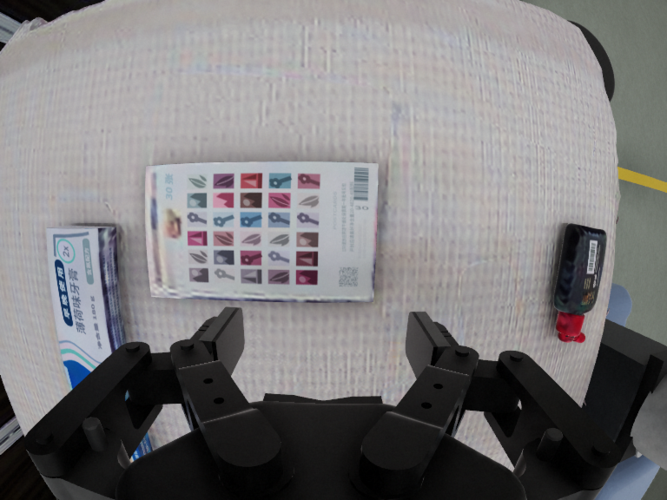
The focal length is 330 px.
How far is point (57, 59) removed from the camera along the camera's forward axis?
203 millimetres

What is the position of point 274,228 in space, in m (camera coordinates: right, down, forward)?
(-0.040, -0.014, 0.221)

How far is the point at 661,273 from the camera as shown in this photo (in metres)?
1.064

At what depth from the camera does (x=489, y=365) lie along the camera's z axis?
0.330ft

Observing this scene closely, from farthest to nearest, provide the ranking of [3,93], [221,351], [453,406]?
[3,93]
[221,351]
[453,406]

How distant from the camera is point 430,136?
0.235 metres

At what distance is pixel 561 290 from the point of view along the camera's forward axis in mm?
240

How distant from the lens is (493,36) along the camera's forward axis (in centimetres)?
22.5

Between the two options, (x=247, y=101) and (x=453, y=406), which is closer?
(x=453, y=406)

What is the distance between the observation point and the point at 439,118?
0.234m

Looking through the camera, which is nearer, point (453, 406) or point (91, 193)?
point (453, 406)

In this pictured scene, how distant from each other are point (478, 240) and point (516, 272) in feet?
0.158

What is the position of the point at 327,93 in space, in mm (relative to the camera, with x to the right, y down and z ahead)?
(-4, -116, 227)

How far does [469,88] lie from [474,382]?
23.0cm

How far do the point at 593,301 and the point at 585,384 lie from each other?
129mm

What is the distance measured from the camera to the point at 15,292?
231mm

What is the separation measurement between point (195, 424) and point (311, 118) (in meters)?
0.211
